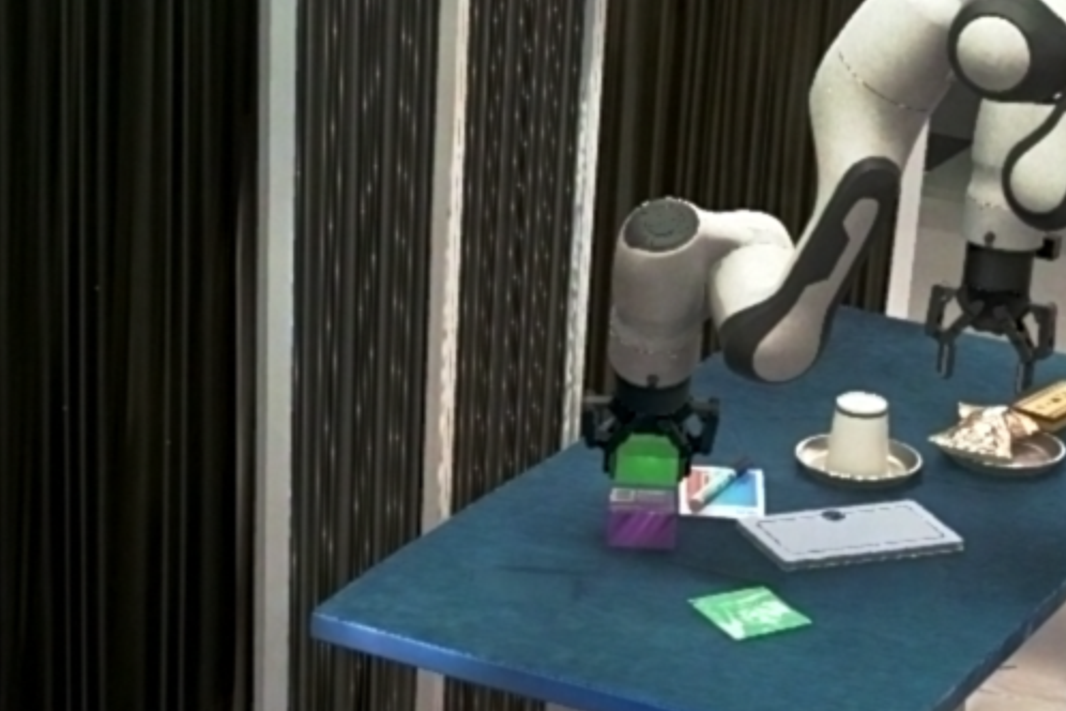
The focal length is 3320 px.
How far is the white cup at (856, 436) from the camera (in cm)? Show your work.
Real size: about 9.6 cm
Edges: (856, 392), (856, 477)
Size in the image = 477 - 392 = 85 px
Depth = focal length * real size / size in the image = 3320 * 9.6 / 85 = 375.0 cm
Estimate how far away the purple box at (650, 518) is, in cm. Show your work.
Real size: about 6.8 cm
Edges: (608, 518), (676, 518)
Size in the image = 676 - 608 = 68 px
Depth = focal length * real size / size in the image = 3320 * 6.8 / 68 = 332.0 cm
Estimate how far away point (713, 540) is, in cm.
337.4
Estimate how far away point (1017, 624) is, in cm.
323.1
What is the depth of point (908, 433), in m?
3.71
